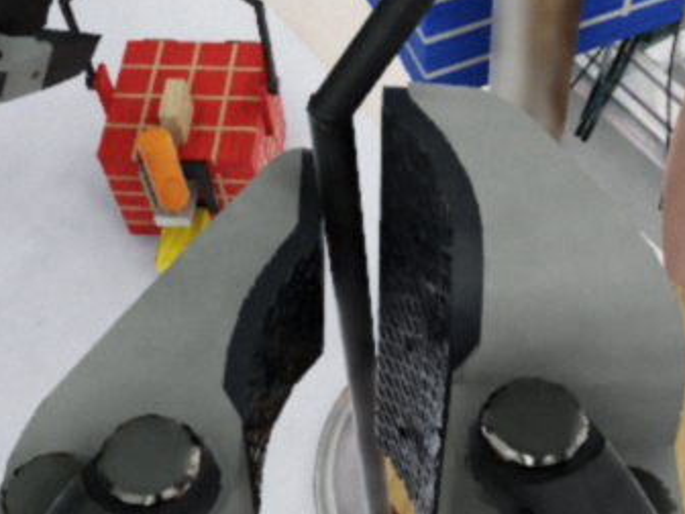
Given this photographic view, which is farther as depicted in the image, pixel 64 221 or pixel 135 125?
pixel 64 221

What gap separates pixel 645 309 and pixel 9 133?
0.537 metres

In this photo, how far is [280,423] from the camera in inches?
18.80

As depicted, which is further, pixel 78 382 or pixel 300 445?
pixel 300 445

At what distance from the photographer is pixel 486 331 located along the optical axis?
87 millimetres

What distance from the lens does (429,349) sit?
4.24 inches

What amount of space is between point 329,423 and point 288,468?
0.026 metres

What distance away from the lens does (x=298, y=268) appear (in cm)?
11.0

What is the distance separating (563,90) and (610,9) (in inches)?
1.42

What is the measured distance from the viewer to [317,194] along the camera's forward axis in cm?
11.5

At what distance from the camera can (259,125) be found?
1.615 feet

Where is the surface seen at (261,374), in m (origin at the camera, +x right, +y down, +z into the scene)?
(-0.008, 0.012, 0.109)

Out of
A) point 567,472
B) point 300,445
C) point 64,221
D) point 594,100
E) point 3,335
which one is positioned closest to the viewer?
point 567,472

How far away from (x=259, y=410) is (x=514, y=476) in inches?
1.53

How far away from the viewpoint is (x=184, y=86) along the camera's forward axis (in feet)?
1.563

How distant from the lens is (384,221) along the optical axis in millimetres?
108

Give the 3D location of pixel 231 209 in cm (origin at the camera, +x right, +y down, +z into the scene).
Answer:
(-1.2, -0.5, 11.3)
